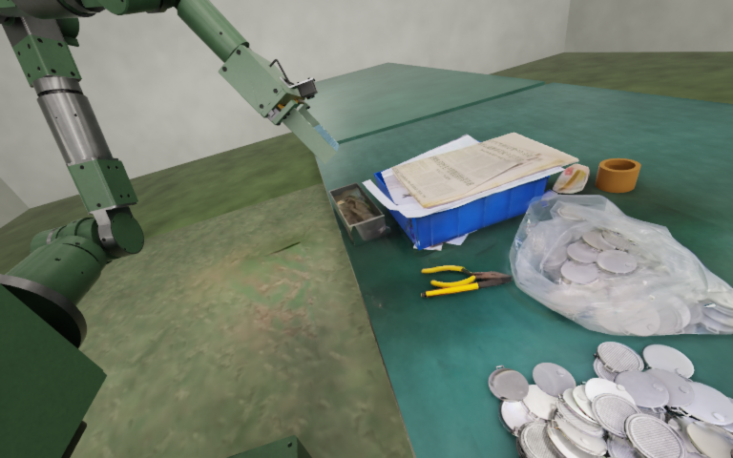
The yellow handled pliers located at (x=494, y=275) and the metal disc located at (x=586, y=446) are 9.6 in apart.
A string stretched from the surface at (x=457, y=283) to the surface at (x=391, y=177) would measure 11.4 in.
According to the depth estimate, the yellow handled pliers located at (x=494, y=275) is 19.0 in from the camera.
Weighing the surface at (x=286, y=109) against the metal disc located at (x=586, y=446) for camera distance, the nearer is the metal disc located at (x=586, y=446).
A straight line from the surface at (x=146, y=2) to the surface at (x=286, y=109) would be 7.5 in long.
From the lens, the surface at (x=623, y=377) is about 12.8 in away.
